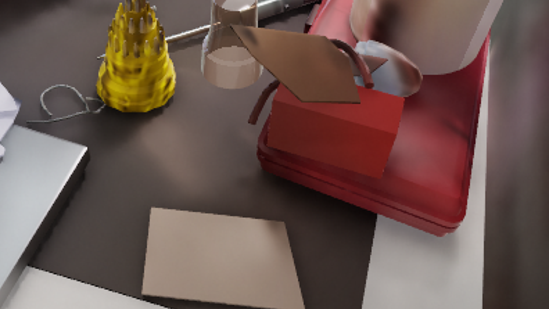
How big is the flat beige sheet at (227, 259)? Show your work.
Real size ≈ 8.6 cm
Edge pixels: (147, 251), (295, 267)
Size in pixels = √((295 − 147)² + (267 − 251)²) = 149 px
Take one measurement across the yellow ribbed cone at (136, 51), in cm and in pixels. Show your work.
Real size ≈ 4.3 cm
Edge pixels: (106, 45), (170, 59)
Size in pixels = √((170 − 106)² + (59 − 45)²) = 66 px
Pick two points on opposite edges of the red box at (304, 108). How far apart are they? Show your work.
Real size ≈ 7.3 cm
Edge pixels: (291, 153), (325, 36)
Size in pixels = √((325 − 291)² + (153 − 36)²) = 122 px
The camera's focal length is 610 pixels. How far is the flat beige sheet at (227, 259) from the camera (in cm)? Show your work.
Depth = focal length × real size / size in pixels = 610 × 8.6 / 149 = 35.2 cm
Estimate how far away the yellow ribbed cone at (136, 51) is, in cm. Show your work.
Depth = focal length × real size / size in pixels = 610 × 4.3 / 66 = 39.7 cm
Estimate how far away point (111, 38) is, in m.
0.395
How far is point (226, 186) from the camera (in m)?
0.391
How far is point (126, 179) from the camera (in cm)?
38.7
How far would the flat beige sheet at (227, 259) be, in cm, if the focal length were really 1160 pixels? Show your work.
Depth = focal length × real size / size in pixels = 1160 × 8.6 / 149 = 67.0 cm
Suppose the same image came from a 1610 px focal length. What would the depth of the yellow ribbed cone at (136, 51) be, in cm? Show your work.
Depth = focal length × real size / size in pixels = 1610 × 4.3 / 66 = 104.9 cm
